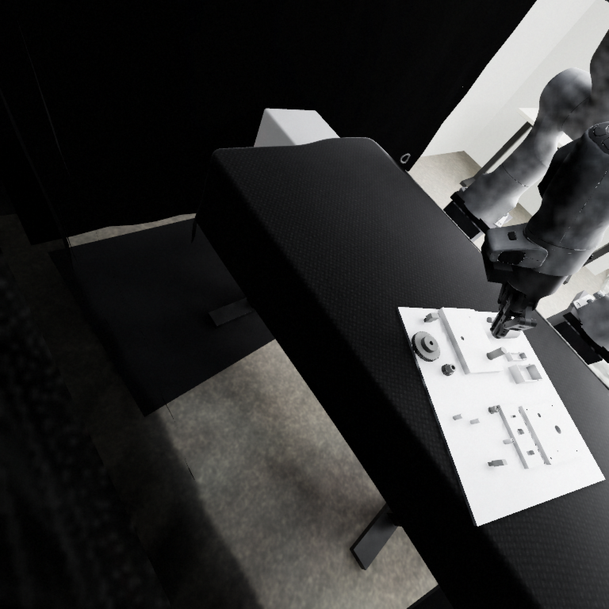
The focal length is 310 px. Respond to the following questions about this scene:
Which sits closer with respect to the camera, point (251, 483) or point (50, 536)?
point (50, 536)

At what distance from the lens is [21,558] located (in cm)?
13.3

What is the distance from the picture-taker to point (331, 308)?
1.926ft

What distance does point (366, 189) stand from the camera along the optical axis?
85.7 centimetres

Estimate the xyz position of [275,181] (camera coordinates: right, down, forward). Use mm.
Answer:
(-67, -287, 720)

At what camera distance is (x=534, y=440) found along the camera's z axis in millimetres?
607

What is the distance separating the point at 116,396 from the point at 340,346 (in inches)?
33.53

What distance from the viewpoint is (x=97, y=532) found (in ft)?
1.075

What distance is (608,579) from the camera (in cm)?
51.8

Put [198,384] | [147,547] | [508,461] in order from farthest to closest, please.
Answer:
1. [198,384]
2. [147,547]
3. [508,461]

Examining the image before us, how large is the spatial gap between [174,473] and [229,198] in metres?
0.855

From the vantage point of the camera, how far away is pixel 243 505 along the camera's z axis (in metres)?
1.002

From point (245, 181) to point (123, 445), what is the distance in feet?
2.877

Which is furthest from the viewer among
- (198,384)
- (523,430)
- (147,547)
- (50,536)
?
(198,384)

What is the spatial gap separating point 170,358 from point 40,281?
1.750 ft

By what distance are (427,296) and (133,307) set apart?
105.8 cm

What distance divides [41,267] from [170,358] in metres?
0.579

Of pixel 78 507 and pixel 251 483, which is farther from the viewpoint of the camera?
pixel 251 483

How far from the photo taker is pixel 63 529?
0.212 metres

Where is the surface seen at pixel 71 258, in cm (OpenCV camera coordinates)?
(-90.2, -18.0, 119.9)

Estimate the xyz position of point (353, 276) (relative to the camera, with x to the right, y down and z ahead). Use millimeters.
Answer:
(103, -60, 656)

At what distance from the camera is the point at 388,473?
59.1 centimetres

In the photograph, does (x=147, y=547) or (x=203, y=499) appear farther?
(x=203, y=499)
